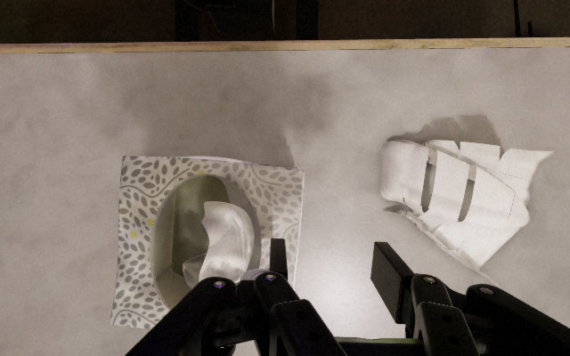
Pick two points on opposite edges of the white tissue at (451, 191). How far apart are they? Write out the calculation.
Real size ≈ 15.0 cm
Edge pixels: (380, 165), (528, 220)
Apparent size = sqrt((528 - 380)^2 + (220 - 165)^2) = 158 px
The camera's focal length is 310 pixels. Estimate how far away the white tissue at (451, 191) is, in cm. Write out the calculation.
Distance from the camera = focal length * real size / apparent size = 310 * 15.0 / 158 = 29.4 cm
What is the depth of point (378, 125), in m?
0.319
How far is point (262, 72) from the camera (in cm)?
31.7
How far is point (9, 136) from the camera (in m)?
0.319
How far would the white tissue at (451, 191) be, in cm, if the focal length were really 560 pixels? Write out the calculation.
Distance from the camera = focal length * real size / apparent size = 560 * 15.0 / 158 = 53.2 cm
